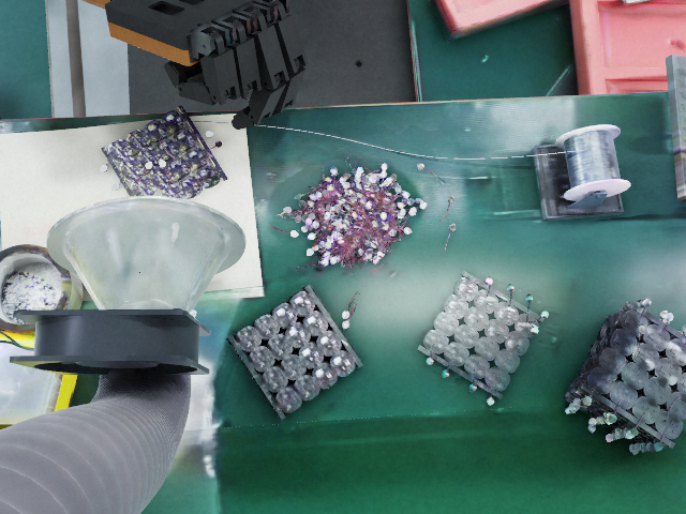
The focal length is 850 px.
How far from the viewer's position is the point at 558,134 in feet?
3.337

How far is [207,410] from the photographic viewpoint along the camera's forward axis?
0.912m

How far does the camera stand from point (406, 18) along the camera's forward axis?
1.451m

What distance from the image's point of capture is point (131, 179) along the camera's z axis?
95.8cm

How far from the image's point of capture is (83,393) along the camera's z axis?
2.970 feet

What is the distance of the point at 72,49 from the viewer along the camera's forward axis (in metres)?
1.718

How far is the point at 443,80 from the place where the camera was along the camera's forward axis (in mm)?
1382

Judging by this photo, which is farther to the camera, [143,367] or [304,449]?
[304,449]

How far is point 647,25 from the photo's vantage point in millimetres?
1390

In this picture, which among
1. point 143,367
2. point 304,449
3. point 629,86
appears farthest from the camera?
point 629,86

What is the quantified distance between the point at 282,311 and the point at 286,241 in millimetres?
85

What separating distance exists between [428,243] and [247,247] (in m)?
0.206

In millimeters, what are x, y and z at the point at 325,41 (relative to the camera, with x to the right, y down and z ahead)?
(-30, -364, 1430)

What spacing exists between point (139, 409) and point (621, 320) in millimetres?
515

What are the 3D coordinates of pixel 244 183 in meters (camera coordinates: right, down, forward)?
(-0.112, -0.084, 0.971)

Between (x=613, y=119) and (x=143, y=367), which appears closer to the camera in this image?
(x=143, y=367)

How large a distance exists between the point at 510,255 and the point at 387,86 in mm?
538

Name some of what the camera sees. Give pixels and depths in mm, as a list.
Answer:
- solder wire holder (586,192): 944 mm
- dark grey extractor fan (132,339): 623 mm
